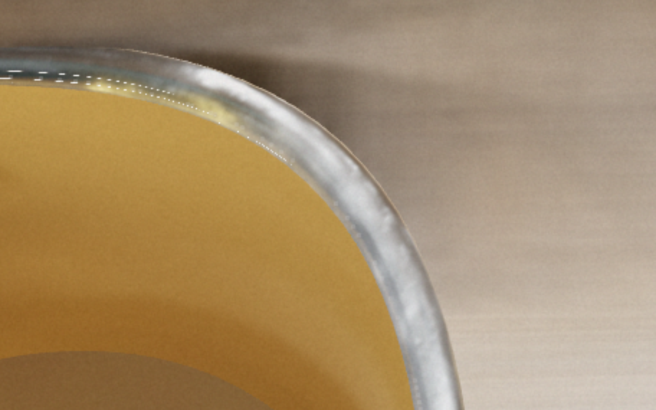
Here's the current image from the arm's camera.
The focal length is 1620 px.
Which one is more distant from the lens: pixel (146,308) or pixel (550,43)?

The farther one is pixel (146,308).

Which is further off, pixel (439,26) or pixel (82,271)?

The farther one is pixel (82,271).

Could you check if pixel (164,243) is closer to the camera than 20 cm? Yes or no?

No

